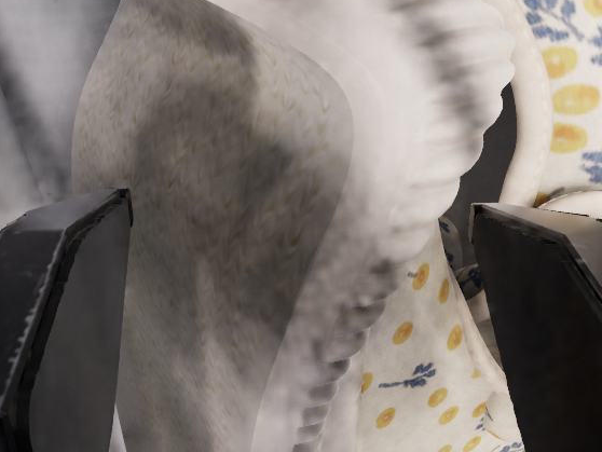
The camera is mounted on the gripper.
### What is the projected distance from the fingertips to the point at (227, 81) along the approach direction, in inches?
0.5 inches.

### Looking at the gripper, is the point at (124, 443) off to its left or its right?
Left.

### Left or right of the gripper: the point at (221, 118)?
Left.

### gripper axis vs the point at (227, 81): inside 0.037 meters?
Yep.

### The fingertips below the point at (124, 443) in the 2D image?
Nope.

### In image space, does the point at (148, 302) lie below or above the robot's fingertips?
Below.

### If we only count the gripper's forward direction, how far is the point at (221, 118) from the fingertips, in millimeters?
10 millimeters.

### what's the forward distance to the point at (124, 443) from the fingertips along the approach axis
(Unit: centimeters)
4.0 centimeters.

